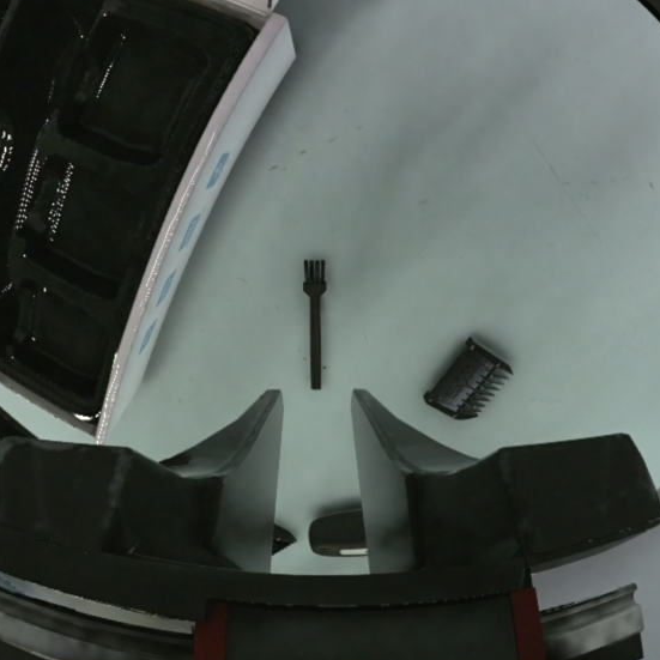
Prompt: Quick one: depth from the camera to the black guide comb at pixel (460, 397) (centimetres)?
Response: 23.1

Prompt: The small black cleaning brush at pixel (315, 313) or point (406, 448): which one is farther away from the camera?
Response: small black cleaning brush at pixel (315, 313)

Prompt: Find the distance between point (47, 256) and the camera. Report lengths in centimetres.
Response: 15.3

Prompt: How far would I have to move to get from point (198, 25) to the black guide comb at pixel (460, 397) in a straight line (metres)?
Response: 0.231

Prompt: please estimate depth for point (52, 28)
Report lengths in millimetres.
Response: 118

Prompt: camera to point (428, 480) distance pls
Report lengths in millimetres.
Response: 61

